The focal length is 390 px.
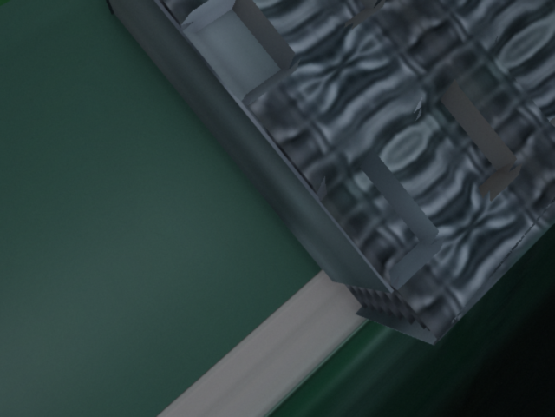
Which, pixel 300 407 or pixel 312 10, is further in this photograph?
pixel 300 407

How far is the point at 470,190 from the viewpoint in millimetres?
202

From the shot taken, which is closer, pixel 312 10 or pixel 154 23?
pixel 312 10

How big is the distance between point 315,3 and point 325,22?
0.45 inches

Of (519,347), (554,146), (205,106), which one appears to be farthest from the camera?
(519,347)

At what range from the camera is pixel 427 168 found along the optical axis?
196 millimetres

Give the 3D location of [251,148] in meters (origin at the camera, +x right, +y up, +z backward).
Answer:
(-0.015, 0.035, -0.227)

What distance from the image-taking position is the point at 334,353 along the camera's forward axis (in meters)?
0.287

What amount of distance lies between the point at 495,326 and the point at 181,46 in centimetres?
30.4

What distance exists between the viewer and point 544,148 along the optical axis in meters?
0.208

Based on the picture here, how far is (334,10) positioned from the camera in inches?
8.12

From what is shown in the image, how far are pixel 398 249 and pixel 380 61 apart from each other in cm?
9.6

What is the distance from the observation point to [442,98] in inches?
8.26

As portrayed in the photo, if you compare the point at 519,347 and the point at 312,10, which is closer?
the point at 312,10

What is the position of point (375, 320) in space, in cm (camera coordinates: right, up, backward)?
(6.3, -7.2, -25.4)

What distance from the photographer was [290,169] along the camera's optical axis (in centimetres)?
19.4

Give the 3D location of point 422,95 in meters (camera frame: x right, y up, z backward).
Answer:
(0.074, 0.057, -0.200)

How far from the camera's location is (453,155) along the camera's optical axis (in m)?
0.208

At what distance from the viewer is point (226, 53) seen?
0.194 metres

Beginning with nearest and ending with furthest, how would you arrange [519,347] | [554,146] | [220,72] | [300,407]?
[220,72] < [554,146] < [300,407] < [519,347]

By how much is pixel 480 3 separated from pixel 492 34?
18 millimetres

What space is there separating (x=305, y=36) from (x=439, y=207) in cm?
10.7

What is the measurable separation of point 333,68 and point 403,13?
2.01 inches
